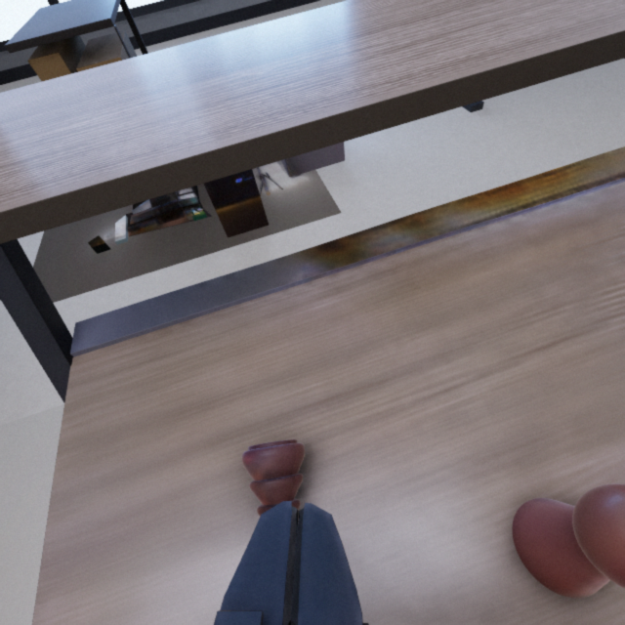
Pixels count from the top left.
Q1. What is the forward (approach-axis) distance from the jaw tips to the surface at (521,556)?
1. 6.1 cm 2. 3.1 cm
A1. 2.

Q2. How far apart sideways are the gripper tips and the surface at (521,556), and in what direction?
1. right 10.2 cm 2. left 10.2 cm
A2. 1.

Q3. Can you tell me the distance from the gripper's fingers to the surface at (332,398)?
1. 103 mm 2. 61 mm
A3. 1.

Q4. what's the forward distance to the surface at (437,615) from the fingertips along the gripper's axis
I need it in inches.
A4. 0.8 in

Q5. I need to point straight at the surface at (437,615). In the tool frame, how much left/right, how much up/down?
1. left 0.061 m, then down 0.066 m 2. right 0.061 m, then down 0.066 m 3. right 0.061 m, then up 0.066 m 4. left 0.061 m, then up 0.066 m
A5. 2.

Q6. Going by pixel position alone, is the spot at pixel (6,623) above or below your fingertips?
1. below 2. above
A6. 1.

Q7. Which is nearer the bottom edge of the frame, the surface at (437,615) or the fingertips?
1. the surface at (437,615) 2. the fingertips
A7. 1.

